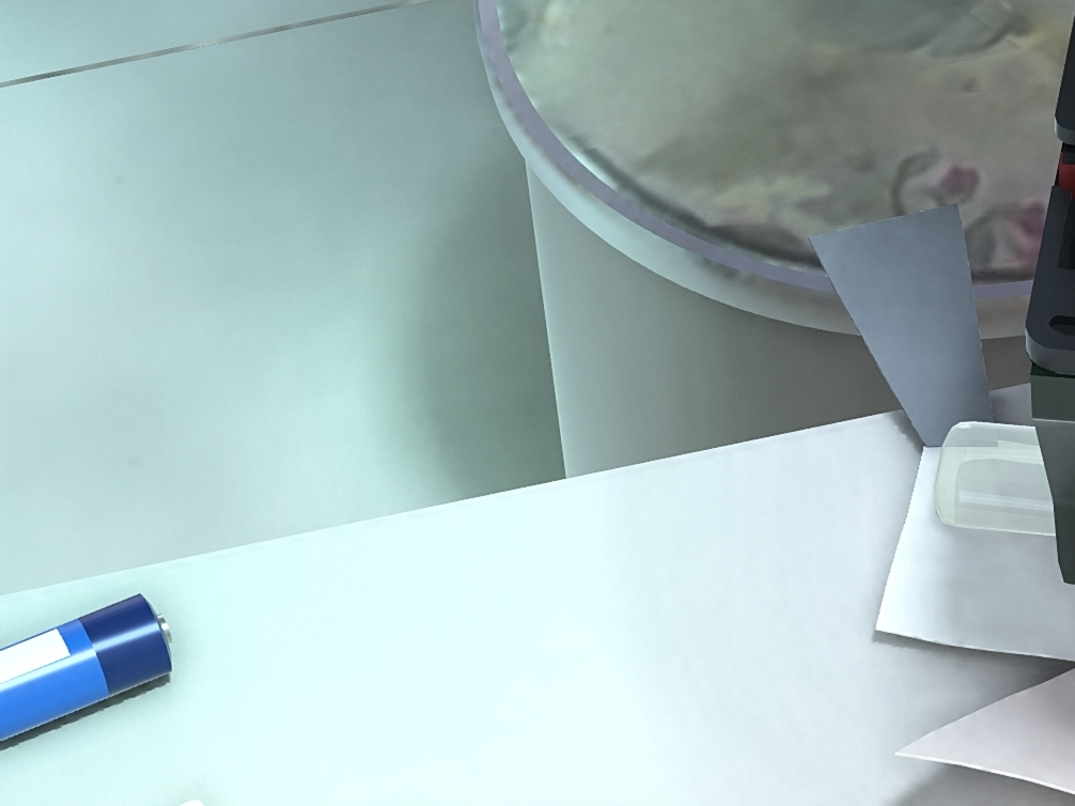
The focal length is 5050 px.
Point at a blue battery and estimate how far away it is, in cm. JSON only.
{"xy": [111, 644], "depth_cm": 83.2}
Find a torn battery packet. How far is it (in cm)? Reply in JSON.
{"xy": [947, 580], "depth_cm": 84.1}
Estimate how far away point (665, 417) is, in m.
1.342
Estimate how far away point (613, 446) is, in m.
1.380
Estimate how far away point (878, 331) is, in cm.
86.7
